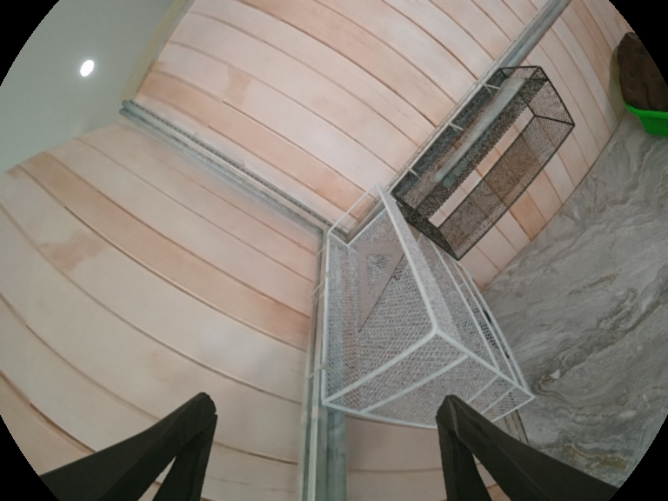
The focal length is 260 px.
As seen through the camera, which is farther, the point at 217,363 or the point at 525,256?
the point at 525,256

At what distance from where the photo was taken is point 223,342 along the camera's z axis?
0.753ft

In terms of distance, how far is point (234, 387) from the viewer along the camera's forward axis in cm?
20.1

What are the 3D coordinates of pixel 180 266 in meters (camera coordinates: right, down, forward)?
(-0.175, 0.018, 0.257)

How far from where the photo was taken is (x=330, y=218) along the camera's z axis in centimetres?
50.3

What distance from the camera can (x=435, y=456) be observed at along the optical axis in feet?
0.85

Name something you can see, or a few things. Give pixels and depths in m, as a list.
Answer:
- white wire rack [430,307]: 0.163 m
- black wire basket [406,209]: 0.413 m
- clear set square [390,267]: 0.302 m

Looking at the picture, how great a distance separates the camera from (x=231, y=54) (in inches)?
13.49

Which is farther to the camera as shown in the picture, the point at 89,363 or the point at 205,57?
the point at 205,57

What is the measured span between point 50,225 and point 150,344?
0.18 m

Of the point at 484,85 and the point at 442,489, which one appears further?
the point at 484,85

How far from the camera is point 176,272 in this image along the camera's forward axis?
247 millimetres

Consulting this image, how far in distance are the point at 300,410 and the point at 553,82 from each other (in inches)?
29.91

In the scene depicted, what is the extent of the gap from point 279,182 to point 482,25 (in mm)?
522

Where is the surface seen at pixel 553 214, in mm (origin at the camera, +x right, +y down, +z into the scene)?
(568, -93, 487)

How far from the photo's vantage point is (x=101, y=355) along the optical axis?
0.14m

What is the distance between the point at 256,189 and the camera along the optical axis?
44.7 cm

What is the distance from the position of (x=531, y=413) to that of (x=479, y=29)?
0.74 metres
